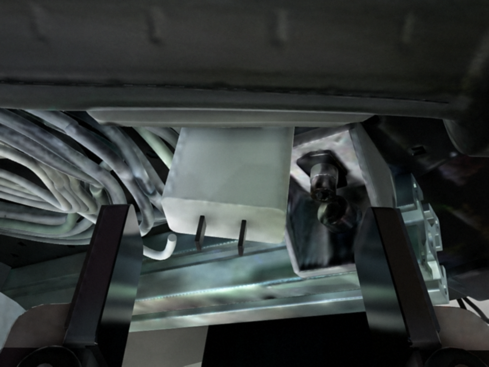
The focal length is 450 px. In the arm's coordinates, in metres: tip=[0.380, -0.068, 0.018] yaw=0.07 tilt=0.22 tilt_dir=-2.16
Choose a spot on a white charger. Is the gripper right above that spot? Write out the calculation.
White charger: pixel (217, 193)
Where the gripper would land: (268, 96)
Error right in the picture ≈ -0.010 m
Error up in the picture ≈ -0.001 m
Picture right, in the arm's axes = (cos(yaw), sin(yaw)) = (cos(0.07), sin(0.07)) = (0.998, 0.070)
Picture up, in the arm's axes = (-sin(yaw), cos(yaw)) = (-0.070, 0.998)
Move = error right × picture right + error up × picture up = -0.010 × (0.998, 0.070) + (-0.001) × (-0.070, 0.998) = (-0.010, -0.002) m
New position = tip + move = (0.380, -0.068) + (-0.010, -0.002) = (0.370, -0.070) m
Distance to move = √((-0.010)² + (-0.002)²) = 0.010 m
Lined up (within 0.02 m)? 0.010 < 0.02, so yes
